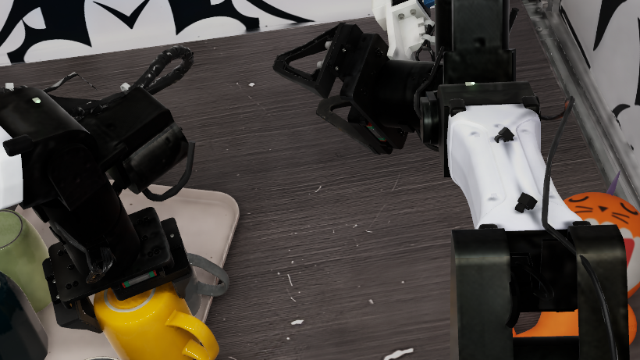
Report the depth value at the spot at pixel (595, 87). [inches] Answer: 52.8 inches
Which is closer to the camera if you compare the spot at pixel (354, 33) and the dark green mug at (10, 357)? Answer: the spot at pixel (354, 33)
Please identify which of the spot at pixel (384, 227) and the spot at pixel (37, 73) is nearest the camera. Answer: the spot at pixel (384, 227)
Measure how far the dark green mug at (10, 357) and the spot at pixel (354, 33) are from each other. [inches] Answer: 18.8 inches
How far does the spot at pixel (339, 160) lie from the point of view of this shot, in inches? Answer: 47.9 inches
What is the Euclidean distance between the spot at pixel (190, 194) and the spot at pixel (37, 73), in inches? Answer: 13.5 inches
